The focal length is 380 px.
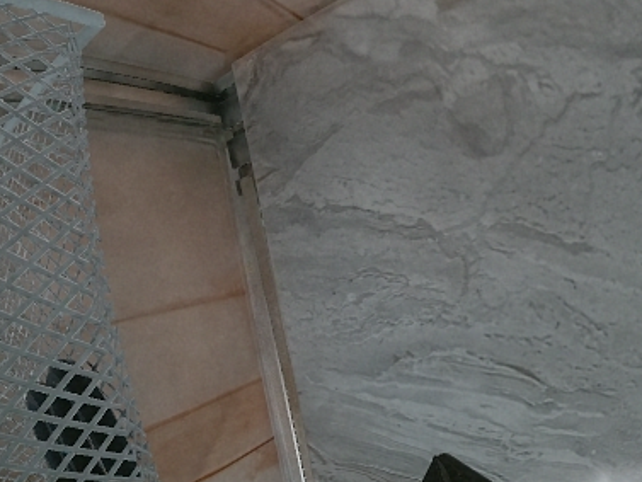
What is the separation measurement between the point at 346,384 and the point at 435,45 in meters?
0.173

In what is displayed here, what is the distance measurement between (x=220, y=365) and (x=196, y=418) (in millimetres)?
43

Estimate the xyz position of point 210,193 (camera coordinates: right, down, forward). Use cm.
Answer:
(-8.2, -3.6, 27.4)

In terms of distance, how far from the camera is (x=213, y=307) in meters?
0.261

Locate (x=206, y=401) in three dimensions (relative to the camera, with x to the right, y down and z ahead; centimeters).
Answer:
(-7.5, 11.2, 24.1)

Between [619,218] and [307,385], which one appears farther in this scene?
[307,385]

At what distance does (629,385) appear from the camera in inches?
4.80

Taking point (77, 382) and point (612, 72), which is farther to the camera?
point (612, 72)

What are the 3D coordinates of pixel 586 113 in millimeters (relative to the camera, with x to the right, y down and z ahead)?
(112, -49, 126)

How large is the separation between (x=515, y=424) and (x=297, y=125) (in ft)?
0.611

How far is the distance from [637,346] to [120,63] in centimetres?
30.7

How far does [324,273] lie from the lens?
0.648 feet

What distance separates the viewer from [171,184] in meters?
0.244

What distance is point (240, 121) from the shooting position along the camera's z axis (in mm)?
250

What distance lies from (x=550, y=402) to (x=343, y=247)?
0.416ft

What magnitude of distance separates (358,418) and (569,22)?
0.215 m

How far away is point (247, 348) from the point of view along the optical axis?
0.926 feet

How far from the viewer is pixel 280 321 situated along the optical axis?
0.779 ft

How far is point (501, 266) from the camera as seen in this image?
15.2 centimetres

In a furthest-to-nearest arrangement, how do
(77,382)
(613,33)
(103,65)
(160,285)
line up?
(160,285) > (103,65) > (613,33) > (77,382)

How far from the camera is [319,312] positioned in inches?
7.91

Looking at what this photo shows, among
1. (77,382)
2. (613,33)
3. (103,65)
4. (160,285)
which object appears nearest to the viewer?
(77,382)

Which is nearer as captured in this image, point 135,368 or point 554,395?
point 554,395
